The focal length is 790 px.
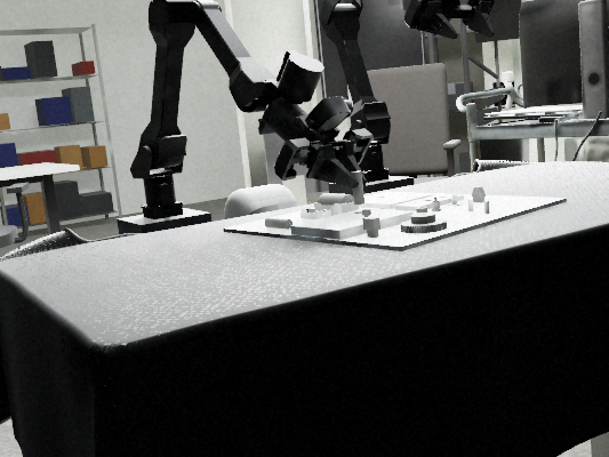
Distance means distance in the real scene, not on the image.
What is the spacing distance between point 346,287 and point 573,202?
21.49 inches

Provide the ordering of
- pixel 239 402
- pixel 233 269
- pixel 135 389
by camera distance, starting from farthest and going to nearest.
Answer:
pixel 233 269 → pixel 239 402 → pixel 135 389

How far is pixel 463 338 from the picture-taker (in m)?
0.889

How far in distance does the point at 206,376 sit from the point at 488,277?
1.167 feet

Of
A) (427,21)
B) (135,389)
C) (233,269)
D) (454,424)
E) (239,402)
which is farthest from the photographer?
(427,21)

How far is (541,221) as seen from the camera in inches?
42.72

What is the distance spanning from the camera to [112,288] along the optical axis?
93.1 cm

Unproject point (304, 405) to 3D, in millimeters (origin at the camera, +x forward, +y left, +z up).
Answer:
(795, 0, -178)

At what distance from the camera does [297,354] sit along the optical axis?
0.787 meters

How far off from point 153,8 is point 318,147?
43.4 centimetres

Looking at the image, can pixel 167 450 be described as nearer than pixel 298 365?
Yes

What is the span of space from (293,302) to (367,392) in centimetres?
13.5

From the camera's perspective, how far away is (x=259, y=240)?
1162 mm

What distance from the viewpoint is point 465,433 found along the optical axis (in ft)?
2.933

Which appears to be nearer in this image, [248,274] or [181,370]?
[181,370]

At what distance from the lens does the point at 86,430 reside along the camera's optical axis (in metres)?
0.754

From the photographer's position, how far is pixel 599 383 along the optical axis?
1.018m

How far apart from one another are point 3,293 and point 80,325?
366 millimetres

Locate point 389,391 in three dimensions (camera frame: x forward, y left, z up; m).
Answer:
(0.846, -0.091, -0.175)

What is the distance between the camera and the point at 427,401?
34.23 inches

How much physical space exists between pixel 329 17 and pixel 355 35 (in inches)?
2.86

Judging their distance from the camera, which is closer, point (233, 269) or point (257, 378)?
point (257, 378)

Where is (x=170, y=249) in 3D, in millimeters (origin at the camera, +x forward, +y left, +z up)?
(1158, 195, -31)
